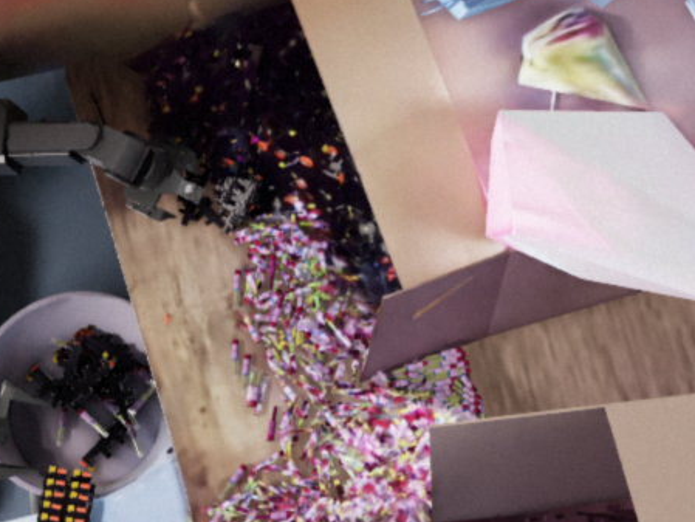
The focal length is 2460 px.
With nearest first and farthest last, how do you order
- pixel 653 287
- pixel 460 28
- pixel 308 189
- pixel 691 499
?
pixel 691 499
pixel 653 287
pixel 460 28
pixel 308 189

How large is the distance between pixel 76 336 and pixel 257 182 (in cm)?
39.5

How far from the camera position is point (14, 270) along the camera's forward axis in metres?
4.682

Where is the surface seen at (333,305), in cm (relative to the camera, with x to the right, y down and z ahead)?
(-2.2, 7.0, 385.3)

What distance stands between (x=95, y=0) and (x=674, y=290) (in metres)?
1.053

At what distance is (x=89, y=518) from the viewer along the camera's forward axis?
371.4 centimetres

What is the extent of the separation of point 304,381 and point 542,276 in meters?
0.434

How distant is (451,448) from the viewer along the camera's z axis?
10.920ft

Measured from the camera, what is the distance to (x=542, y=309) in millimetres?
3845

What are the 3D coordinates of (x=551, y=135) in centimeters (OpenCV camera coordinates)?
(28.7, -17.6, 346.3)

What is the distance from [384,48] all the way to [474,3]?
0.153 meters

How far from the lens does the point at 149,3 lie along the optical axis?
390.1cm

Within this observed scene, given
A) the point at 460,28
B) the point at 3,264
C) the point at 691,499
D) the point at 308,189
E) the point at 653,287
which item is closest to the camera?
the point at 691,499

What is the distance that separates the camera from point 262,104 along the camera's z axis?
390.4 cm

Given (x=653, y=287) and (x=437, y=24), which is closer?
(x=653, y=287)

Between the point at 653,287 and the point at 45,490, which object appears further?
the point at 45,490

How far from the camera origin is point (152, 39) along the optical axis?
4029 mm

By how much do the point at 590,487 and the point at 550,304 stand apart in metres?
0.334

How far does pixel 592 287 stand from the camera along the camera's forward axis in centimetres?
381.7

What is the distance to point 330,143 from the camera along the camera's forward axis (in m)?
3.887

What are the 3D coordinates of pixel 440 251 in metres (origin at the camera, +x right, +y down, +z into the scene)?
(0.135, -0.014, 3.593)

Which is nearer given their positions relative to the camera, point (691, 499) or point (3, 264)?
point (691, 499)

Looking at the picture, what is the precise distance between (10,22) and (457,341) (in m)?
0.859
